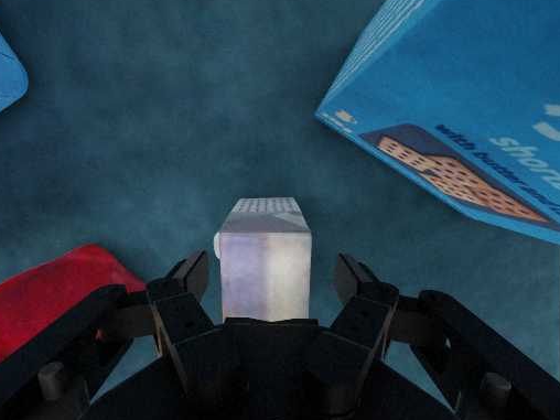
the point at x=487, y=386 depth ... 6.1 cm
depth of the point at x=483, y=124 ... 7.7 cm
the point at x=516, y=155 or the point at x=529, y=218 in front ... The point at x=516, y=155
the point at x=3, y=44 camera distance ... 15.2 cm
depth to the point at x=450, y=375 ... 8.0 cm
